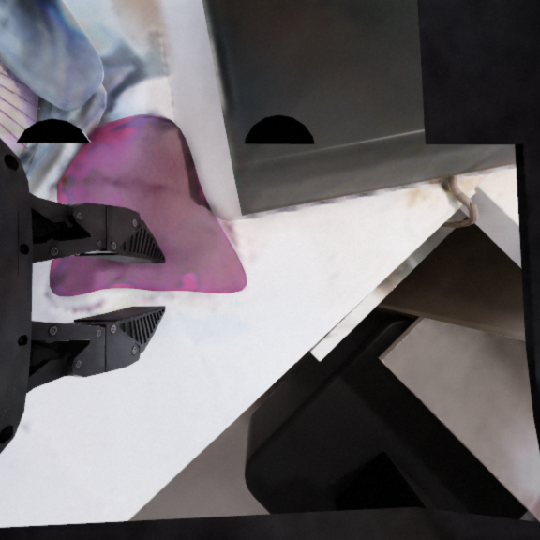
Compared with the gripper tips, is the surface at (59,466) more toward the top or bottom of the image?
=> The surface at (59,466) is closer to the bottom edge than the gripper tips.
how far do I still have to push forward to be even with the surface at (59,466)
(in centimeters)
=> Around 1.0 cm to go.
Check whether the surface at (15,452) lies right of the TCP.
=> No
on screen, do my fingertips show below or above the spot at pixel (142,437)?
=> The fingertips appear above the spot at pixel (142,437) in the frame.
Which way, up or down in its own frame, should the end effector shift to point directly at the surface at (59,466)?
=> Shift down.
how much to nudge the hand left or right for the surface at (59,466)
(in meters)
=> 0.077 m left or so.
